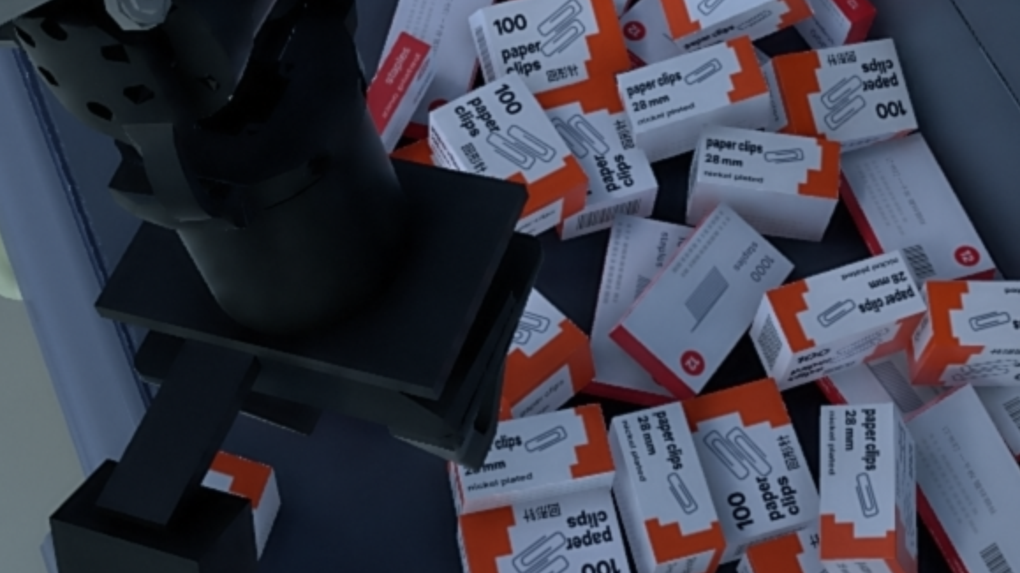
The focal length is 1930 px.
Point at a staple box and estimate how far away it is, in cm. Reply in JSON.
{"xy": [661, 332], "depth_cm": 67.6}
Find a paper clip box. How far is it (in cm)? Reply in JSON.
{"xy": [990, 348], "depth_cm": 66.3}
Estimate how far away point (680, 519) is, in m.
0.634
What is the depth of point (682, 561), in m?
0.631
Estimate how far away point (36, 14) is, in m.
0.400
